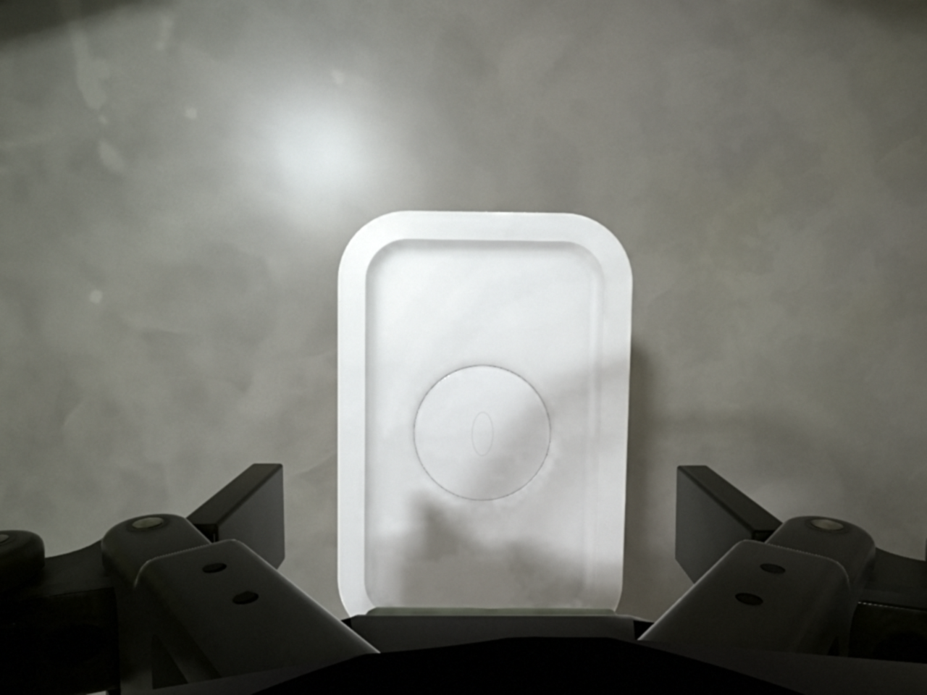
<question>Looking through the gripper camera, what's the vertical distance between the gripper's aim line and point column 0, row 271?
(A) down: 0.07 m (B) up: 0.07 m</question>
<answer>B</answer>
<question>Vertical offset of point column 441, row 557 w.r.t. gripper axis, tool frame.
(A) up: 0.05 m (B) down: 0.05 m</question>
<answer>B</answer>
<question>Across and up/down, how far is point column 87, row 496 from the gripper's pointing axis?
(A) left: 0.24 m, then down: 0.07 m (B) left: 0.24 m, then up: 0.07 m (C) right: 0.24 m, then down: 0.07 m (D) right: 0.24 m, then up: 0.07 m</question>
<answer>A</answer>
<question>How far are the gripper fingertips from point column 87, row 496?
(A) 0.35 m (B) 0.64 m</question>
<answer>A</answer>
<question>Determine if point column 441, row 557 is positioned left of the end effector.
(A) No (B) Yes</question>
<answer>B</answer>
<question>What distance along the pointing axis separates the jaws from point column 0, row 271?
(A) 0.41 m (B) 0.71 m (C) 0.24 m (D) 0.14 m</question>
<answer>C</answer>
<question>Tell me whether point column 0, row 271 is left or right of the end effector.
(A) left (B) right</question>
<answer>A</answer>
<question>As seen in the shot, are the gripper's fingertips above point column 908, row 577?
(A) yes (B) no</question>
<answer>A</answer>
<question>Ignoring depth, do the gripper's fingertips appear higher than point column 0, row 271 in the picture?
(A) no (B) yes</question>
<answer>A</answer>
